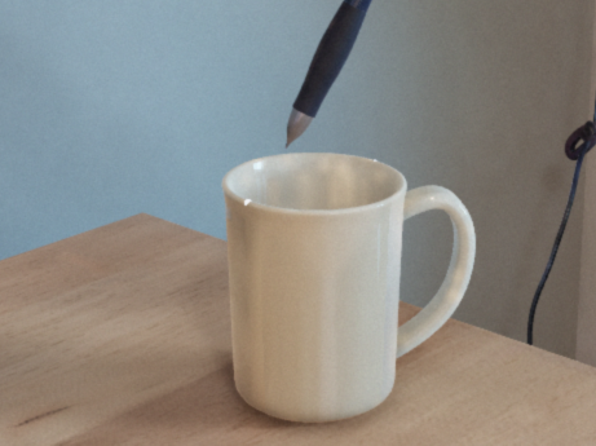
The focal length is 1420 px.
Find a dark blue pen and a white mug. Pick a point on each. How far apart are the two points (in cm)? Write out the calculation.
Dark blue pen: pixel (336, 42), depth ≈ 57.2 cm
White mug: pixel (292, 292), depth ≈ 58.1 cm
Offset across the image ≈ 10.3 cm
Depth offset = 58.1 - 57.2 = 0.9 cm
Distance = sqrt(offset across the image^2 + depth offset^2) = sqrt(10.3^2 + 0.9^2) = 10.3 cm
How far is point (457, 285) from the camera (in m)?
0.624
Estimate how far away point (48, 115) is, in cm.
92.9
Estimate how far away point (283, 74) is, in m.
1.096
